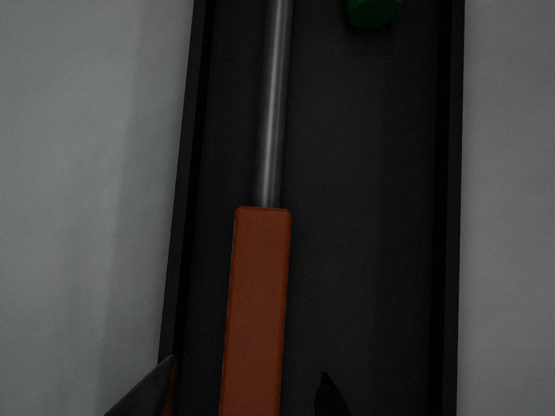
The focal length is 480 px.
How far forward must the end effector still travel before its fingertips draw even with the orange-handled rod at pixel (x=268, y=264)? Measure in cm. 3.5
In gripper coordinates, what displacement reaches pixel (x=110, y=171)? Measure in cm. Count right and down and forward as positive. [-5.5, -2.1, 7.1]
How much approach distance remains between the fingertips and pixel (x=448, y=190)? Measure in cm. 5.4
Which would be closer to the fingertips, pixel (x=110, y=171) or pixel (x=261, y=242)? pixel (x=261, y=242)
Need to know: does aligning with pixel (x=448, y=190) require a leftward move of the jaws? no
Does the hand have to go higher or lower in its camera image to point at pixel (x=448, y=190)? up
